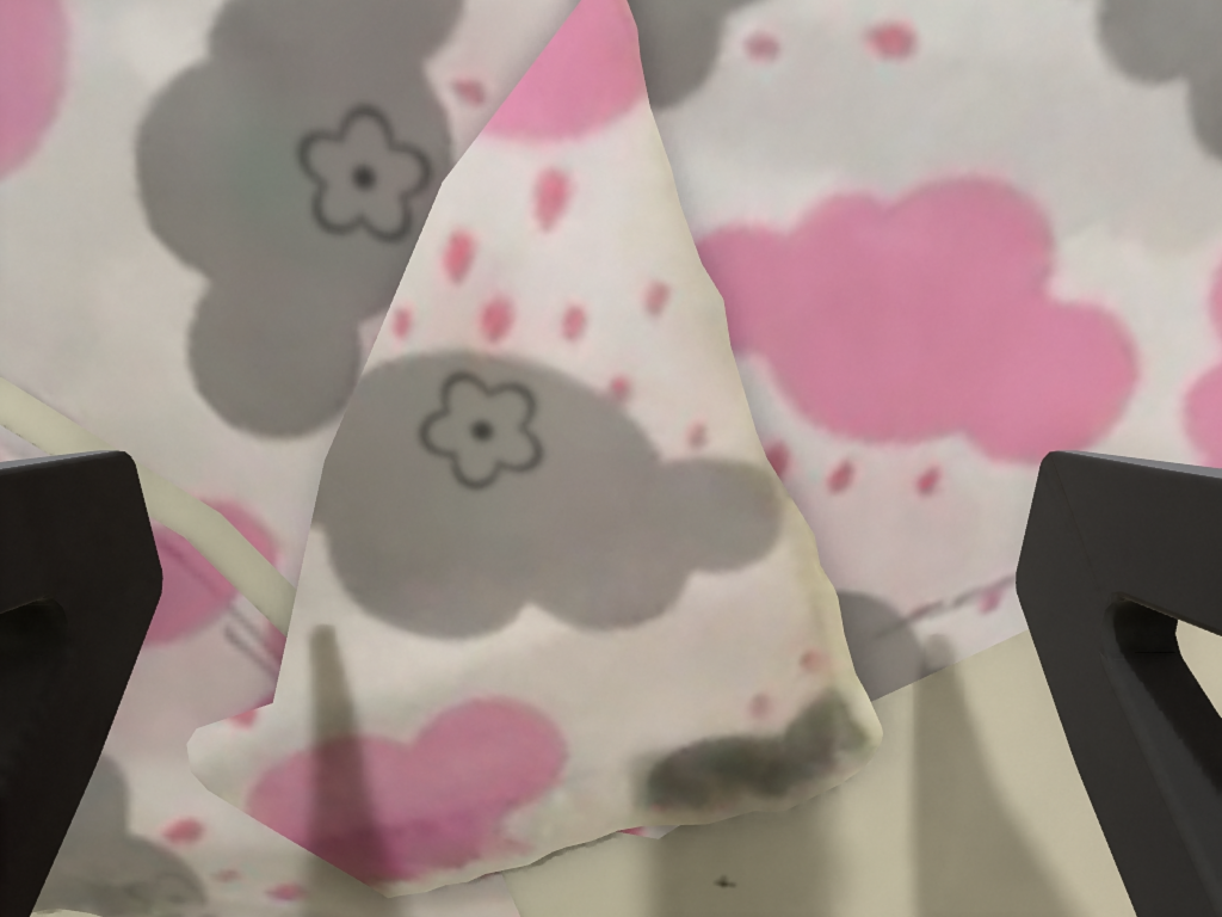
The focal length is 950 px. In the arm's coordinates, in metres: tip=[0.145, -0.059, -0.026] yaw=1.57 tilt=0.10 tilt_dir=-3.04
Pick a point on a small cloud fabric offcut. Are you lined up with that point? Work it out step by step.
Small cloud fabric offcut: pixel (456, 591)
Where the gripper would land: (597, 409)
Gap right in the image ~ -0.019 m
Gap up in the image ~ -0.025 m
Image right, in the arm's axes = (cos(yaw), sin(yaw)) = (cos(1.57), sin(1.57)) = (0.001, 1.000)
Image up, in the arm's axes = (-sin(yaw), cos(yaw)) = (-1.000, 0.001)
Move = gap right * image right + gap up * image up = -0.019 * (0.001, 1.000) + (-0.025) * (-1.000, 0.001) = (0.025, -0.019) m
Goal = tip + move = (0.145, -0.059) + (0.025, -0.019) = (0.170, -0.078) m
Length of the move = sqrt(0.025**2 + (-0.019)**2) = 0.031 m
Lined up (within 0.02 m)? 0.031 >= 0.02, so no
